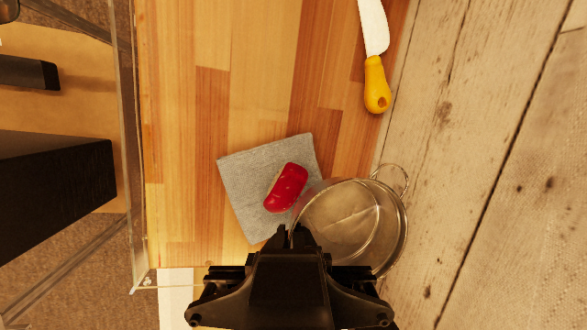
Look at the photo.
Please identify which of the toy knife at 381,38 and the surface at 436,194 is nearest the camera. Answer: The surface at 436,194.
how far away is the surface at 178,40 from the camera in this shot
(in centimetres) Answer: ~16.5 cm.
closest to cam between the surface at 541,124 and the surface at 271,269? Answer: The surface at 271,269.
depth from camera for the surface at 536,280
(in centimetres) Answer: ~9.5 cm.
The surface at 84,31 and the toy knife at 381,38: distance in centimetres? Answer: ~48.5 cm.
